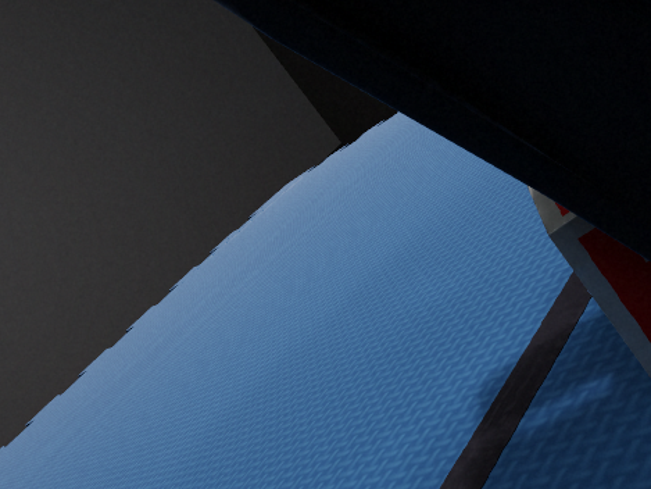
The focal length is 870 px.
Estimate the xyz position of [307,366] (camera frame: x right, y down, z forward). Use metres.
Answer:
(-0.006, 0.039, 0.278)

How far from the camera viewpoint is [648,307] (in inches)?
4.91

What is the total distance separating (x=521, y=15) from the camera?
3.84 inches

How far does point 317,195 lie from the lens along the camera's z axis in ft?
2.06

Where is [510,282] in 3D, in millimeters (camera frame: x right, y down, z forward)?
(46, 10, 215)

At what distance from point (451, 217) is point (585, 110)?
211 millimetres

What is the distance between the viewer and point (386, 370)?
8.81 inches

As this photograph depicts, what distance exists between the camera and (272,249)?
0.55 meters

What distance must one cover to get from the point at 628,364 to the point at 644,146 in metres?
0.06

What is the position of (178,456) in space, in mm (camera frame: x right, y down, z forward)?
(-50, 72, 294)

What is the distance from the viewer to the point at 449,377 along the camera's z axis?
0.629 feet

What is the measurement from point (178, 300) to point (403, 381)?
18.93 inches

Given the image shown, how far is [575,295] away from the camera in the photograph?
182mm

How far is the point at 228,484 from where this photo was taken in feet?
0.77

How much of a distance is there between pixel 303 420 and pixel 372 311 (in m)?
0.05

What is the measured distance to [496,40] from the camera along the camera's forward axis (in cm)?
9.9
